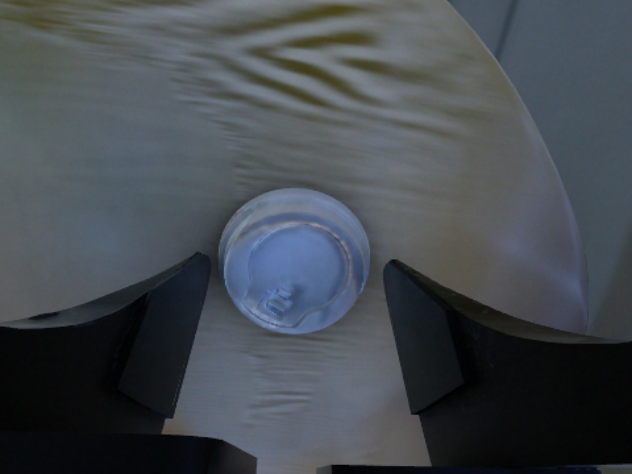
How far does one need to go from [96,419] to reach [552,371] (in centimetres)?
9.8

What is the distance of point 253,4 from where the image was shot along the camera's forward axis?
12.0 cm

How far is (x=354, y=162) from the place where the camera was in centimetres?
14.7

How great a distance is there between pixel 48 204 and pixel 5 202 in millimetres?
20

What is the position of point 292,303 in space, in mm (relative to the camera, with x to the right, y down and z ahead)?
(-12, 34, 155)

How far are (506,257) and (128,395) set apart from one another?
18.2 cm

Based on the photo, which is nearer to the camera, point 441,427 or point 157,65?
point 441,427

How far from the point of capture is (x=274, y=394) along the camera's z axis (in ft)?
0.662

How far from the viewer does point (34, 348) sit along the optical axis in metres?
0.052

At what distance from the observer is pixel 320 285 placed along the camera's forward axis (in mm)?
153

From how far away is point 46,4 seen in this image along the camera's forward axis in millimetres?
115

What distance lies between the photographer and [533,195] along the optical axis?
15.9 cm

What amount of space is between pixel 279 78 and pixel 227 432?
0.229 m

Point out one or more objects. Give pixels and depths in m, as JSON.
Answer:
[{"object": "lid", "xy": [262, 257], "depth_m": 0.145}]

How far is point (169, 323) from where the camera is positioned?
10.3 cm

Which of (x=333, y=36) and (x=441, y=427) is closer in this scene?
(x=441, y=427)

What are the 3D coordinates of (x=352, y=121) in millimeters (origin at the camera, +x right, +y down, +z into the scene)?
(16, -52, 139)

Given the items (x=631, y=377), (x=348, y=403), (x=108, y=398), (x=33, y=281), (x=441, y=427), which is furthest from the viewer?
(x=348, y=403)
